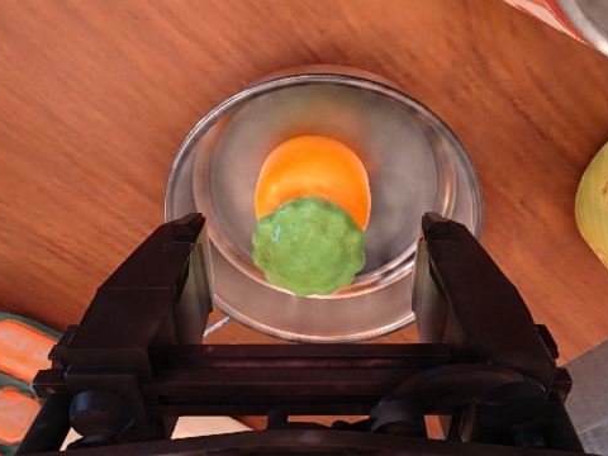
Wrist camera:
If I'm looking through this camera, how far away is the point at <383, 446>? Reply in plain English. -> The point at <383, 446> lies at roughly 7.4 centimetres from the camera.
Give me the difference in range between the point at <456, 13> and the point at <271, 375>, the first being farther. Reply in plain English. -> Along the optical axis, the point at <456, 13> lies beyond the point at <271, 375> by 5.5 centimetres.
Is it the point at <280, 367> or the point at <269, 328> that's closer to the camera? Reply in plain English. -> Of the point at <280, 367> and the point at <269, 328>, the camera is closer to the point at <280, 367>.
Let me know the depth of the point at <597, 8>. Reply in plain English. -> From the lens, the point at <597, 8> is about 7.8 centimetres away.
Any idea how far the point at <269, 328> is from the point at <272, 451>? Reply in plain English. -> The 3D distance between the point at <269, 328> and the point at <272, 451> comes to 10.7 centimetres.
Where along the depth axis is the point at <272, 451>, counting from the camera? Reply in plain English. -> Looking through the camera, the point at <272, 451> is about 7.5 centimetres away.
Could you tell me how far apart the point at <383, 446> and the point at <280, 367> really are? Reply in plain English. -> The distance separating the point at <383, 446> and the point at <280, 367> is roughly 3.0 centimetres.
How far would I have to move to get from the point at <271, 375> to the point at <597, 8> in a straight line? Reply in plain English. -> The straight-line distance between the point at <271, 375> and the point at <597, 8> is 8.3 centimetres.
